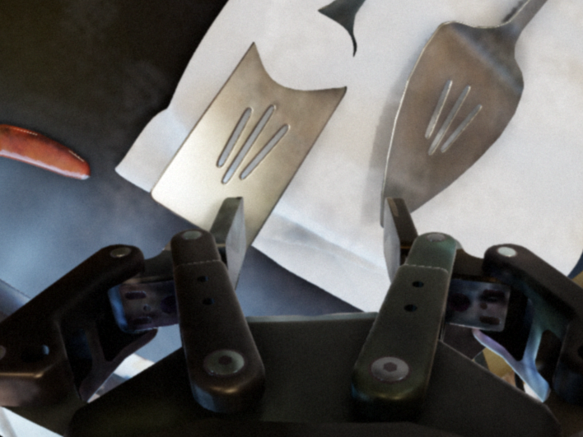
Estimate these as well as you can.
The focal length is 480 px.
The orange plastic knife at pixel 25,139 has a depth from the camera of 10.7 in.
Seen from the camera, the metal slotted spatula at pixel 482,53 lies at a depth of 8.6 in.
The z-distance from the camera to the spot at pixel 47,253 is 12.7 in.
